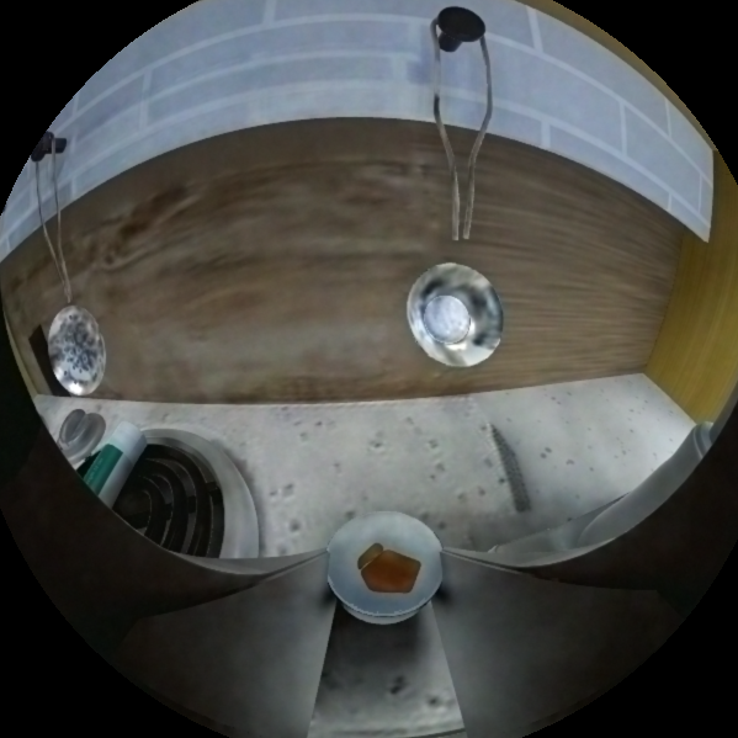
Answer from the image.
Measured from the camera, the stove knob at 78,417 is 4.7 in away.
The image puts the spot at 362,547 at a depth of 2.7 in.
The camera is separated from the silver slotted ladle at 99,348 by 3.9 in.
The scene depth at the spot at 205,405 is 6.4 in.
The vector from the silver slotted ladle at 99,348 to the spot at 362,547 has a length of 6.2 in.
